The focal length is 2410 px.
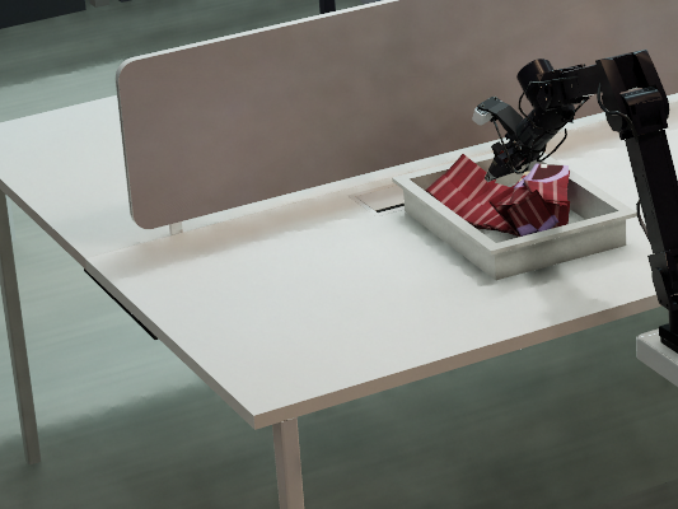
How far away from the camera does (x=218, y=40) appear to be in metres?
4.206

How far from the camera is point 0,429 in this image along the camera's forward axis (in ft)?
17.244

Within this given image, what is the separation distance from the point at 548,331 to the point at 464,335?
0.136 meters

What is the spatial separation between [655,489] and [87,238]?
4.287 ft

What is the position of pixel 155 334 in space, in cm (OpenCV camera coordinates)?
(-30.3, 13.2, 398.9)

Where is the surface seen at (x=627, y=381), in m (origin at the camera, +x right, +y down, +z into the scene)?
(0.631, 0.277, 5.262)

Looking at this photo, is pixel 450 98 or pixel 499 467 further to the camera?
pixel 499 467

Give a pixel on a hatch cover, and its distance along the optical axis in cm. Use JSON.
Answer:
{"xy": [378, 197], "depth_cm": 439.0}

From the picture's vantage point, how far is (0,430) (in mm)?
5251

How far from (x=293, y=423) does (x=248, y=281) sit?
18.06 inches

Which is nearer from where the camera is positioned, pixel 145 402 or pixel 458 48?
pixel 458 48

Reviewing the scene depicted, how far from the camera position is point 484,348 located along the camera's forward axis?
382.5 centimetres

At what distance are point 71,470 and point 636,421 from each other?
119.6 cm

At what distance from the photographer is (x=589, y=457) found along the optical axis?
16.307 ft

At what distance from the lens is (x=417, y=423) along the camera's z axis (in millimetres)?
5154

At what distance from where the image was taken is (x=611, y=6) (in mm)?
4561

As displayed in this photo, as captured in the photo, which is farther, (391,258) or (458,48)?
(458,48)

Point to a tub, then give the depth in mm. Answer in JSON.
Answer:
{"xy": [599, 218], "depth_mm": 4086}

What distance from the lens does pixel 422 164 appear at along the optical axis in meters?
4.518
